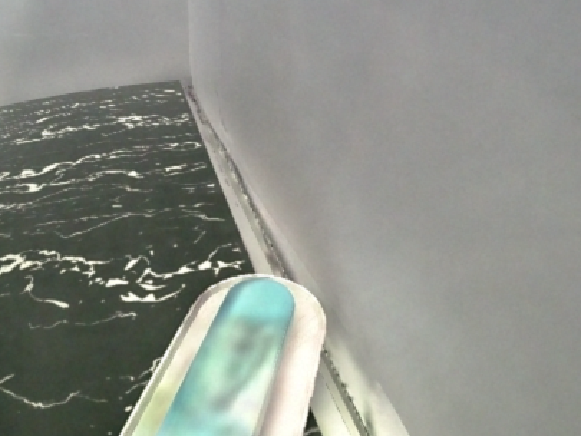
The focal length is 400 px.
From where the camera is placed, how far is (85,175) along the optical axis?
357mm

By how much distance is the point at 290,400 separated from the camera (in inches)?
6.52

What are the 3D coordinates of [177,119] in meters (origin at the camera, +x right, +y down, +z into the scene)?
(-0.148, -0.132, 0.511)

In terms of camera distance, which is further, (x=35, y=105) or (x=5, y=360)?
(x=35, y=105)

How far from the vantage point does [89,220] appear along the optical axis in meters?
0.29

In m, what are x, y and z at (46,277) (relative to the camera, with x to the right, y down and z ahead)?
(-0.158, 0.036, 0.227)

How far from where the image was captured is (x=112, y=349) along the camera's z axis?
18.5 centimetres

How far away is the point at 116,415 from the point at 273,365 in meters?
0.07

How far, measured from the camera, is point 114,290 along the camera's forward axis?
0.22 meters

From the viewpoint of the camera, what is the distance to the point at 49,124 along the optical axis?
50.6 centimetres

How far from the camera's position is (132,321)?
0.20m

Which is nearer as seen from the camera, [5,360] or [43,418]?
[43,418]

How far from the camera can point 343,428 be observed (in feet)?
0.58

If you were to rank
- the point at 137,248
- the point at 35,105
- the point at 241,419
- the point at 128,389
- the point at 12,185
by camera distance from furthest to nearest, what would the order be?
the point at 35,105
the point at 12,185
the point at 137,248
the point at 128,389
the point at 241,419

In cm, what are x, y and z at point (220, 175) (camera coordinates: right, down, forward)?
(-7.1, -4.4, 40.7)

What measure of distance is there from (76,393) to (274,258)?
7.02 inches

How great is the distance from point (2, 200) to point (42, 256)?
125 millimetres

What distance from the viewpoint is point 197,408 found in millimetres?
143

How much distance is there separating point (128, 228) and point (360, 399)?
200 mm

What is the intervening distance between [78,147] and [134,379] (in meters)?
0.35

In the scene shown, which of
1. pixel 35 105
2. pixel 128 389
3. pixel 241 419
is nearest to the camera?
pixel 241 419

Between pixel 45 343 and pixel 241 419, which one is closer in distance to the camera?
pixel 241 419

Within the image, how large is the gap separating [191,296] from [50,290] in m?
0.09
